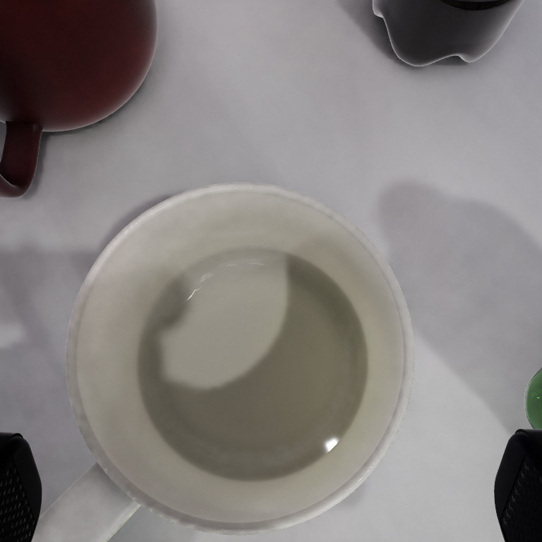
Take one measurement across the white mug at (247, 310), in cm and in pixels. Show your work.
Actual size ≈ 8.1 cm
Edges: (210, 532), (269, 184)
Size in the image = √((269 − 210)² + (532 − 184)²) = 353 px
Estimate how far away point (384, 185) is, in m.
0.225
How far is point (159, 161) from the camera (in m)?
0.228
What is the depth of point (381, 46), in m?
0.239
